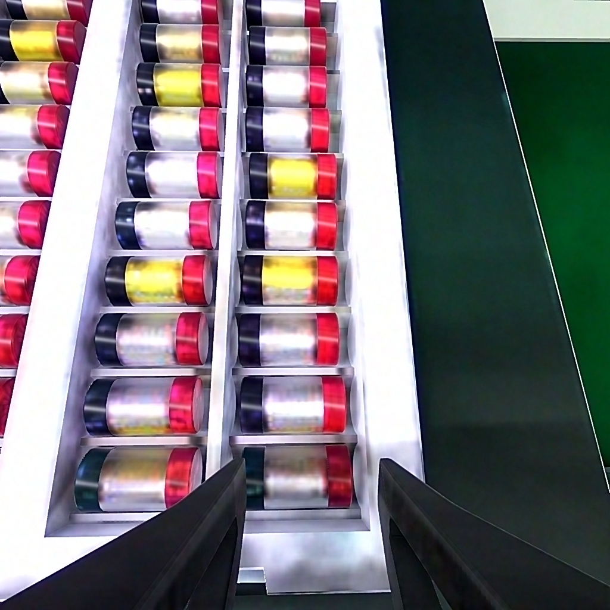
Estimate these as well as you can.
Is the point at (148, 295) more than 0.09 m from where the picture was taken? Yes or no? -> yes
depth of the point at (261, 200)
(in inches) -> 6.3 in
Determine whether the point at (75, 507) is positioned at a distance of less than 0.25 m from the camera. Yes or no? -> yes
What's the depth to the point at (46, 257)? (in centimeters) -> 14.3 cm
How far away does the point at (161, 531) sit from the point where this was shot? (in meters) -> 0.064 m
